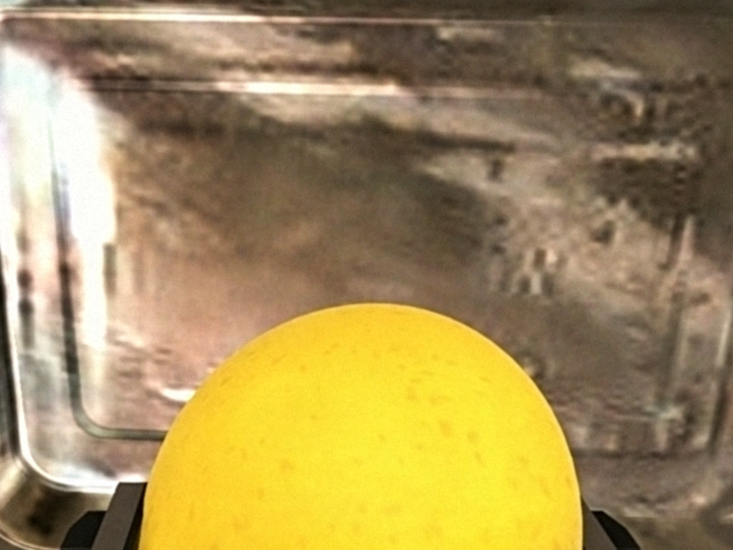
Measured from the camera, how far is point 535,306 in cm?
21.1

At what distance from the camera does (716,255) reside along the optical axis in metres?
0.211

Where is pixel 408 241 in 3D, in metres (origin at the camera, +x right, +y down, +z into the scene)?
(0.011, -0.009, 0.202)

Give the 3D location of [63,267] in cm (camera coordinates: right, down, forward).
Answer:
(-8.6, -0.2, 19.6)

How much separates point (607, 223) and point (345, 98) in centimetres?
8.0

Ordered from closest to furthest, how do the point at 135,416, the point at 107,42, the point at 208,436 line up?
the point at 208,436, the point at 107,42, the point at 135,416

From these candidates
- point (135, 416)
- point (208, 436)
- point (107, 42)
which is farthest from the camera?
point (135, 416)

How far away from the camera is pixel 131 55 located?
18.2cm

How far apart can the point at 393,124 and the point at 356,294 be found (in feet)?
0.159

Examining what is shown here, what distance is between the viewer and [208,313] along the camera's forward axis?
0.666 feet

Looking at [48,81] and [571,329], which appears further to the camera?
[571,329]

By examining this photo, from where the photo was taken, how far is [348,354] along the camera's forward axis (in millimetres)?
118

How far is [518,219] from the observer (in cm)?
20.3

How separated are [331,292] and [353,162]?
37mm

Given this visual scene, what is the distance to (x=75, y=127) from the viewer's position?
0.185 m

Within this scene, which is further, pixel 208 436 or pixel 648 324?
pixel 648 324

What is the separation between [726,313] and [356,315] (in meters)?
0.133

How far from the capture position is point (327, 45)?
0.186m

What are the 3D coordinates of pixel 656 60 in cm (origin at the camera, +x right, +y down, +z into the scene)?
(7.5, -5.6, 19.5)

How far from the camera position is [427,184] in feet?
0.650

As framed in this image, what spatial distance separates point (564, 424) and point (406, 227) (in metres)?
0.076

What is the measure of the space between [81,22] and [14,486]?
136mm

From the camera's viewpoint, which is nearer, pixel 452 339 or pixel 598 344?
pixel 452 339
